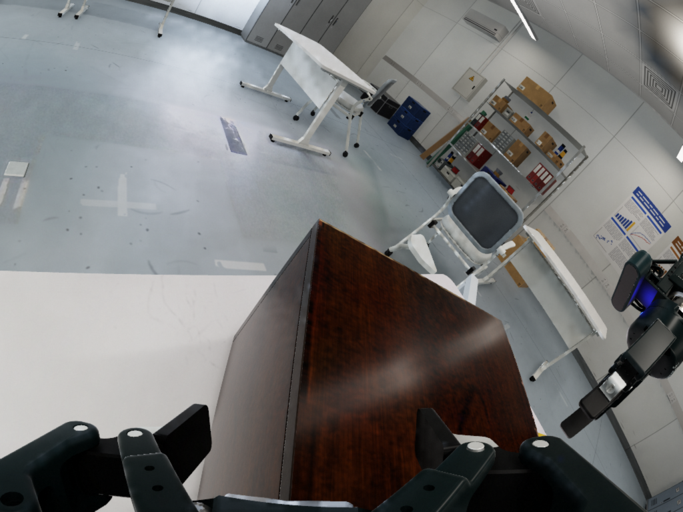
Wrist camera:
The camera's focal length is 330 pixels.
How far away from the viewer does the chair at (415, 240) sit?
Maybe 194.6 centimetres.

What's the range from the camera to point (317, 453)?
Around 14.1 centimetres.

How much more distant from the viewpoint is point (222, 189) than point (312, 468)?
Around 165.5 centimetres, I think.

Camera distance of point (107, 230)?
Maybe 116.0 centimetres.

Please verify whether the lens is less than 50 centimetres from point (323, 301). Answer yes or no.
yes

